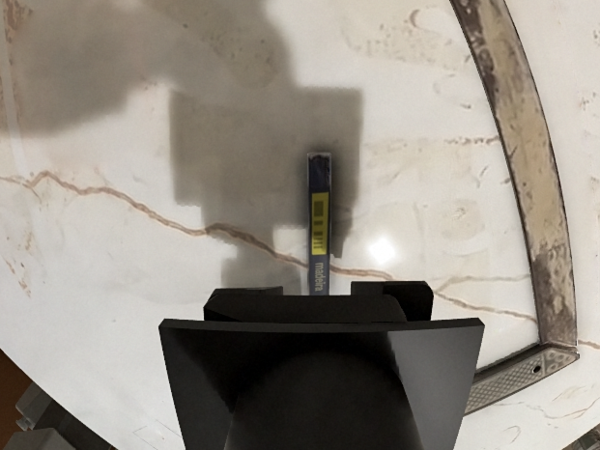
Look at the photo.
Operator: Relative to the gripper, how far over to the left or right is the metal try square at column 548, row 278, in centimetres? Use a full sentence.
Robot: To line the gripper up with the metal try square at column 548, row 278, it needs to move 17.3 cm right.
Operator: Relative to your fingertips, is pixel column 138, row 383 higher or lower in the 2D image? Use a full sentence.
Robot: In the 2D image, pixel column 138, row 383 appears lower than the fingertips.
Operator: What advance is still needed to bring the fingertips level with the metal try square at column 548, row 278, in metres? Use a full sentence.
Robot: Along the tool axis, the metal try square at column 548, row 278 sits beyond the tool tip by 0.026 m.
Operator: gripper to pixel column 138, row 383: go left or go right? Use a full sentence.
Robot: For alignment with pixel column 138, row 383, the direction of travel is left.
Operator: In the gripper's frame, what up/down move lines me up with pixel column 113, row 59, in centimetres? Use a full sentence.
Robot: The TCP, moving up or down in gripper coordinates to center on pixel column 113, row 59, needs to go 14.1 cm up.
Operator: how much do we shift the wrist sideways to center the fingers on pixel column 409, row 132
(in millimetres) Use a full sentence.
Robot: For the fingers to line up with pixel column 409, row 132, the hand should shift 53 mm right.
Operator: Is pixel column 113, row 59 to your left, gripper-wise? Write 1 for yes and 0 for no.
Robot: 1
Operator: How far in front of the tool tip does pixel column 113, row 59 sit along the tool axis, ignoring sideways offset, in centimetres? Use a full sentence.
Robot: To be level with pixel column 113, row 59, the gripper must still advance 1.1 cm.
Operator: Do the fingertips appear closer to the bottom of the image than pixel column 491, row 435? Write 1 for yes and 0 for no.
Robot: 0.
